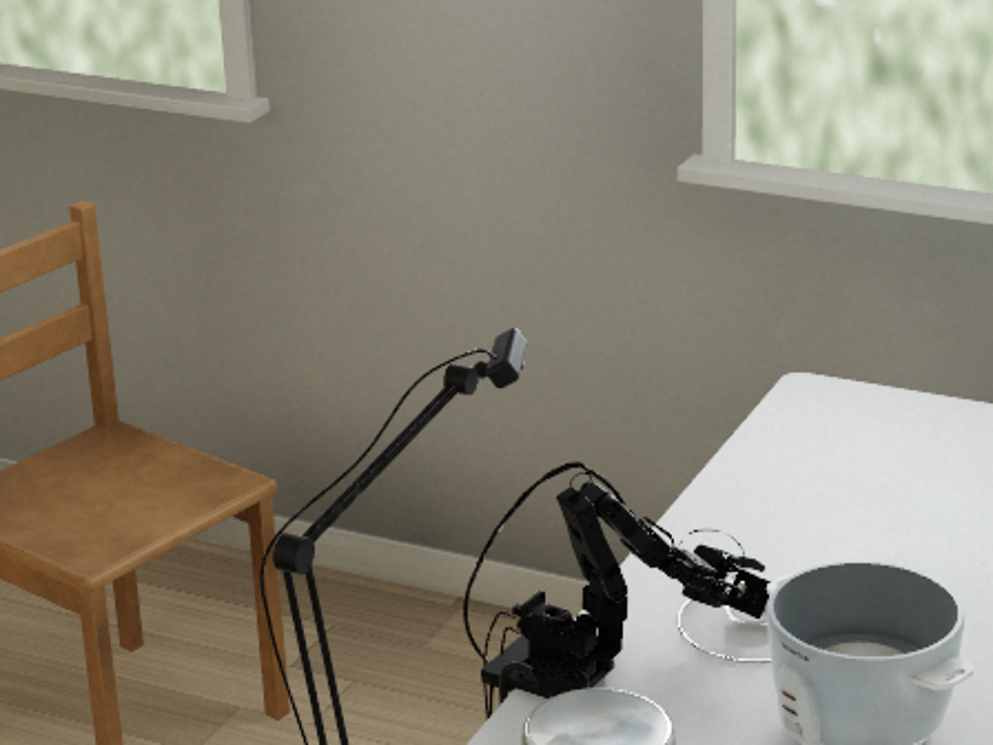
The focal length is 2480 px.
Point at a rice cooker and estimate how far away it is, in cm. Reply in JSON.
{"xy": [889, 684], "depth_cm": 269.5}
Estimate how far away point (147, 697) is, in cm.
433.6
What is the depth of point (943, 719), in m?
2.789
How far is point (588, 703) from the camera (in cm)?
275.6
